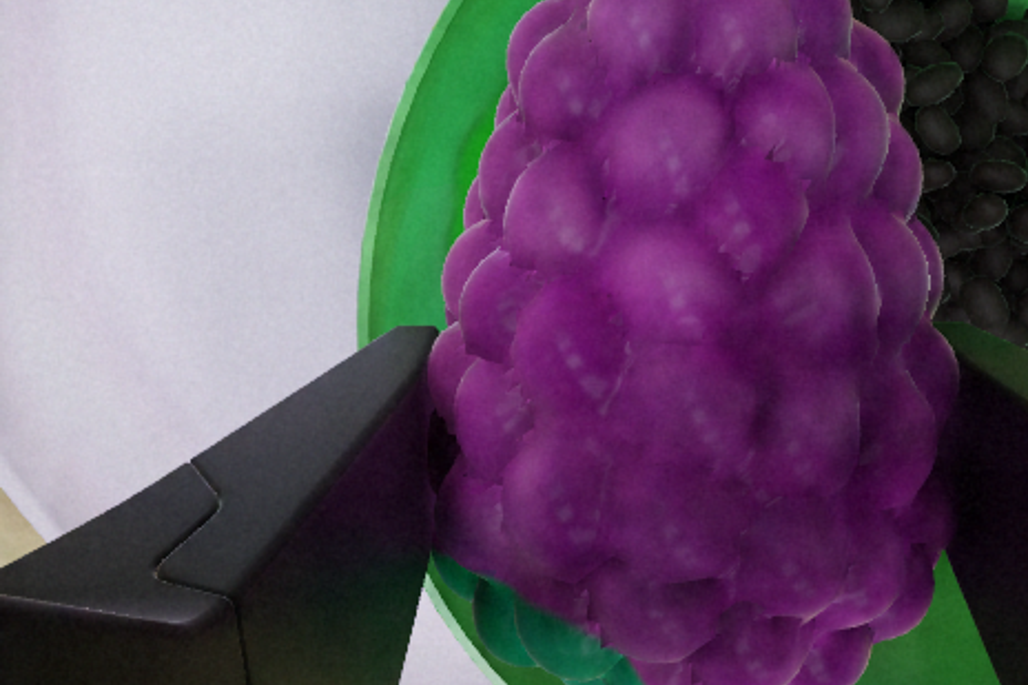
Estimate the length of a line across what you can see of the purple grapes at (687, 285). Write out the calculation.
True size ≈ 4.0 cm
Edge pixels: (443, 290), (943, 281)
Size in the image = sqrt((943 - 443)^2 + (290 - 281)^2) = 500 px
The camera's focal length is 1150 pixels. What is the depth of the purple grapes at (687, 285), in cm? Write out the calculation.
Distance = focal length * true size / size in the image = 1150 * 4.0 / 500 = 9.2 cm
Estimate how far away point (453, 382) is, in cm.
9.4
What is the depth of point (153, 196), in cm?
20.3
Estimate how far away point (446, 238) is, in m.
0.185
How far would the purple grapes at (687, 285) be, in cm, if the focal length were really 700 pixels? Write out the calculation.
Distance = focal length * true size / size in the image = 700 * 4.0 / 500 = 5.6 cm
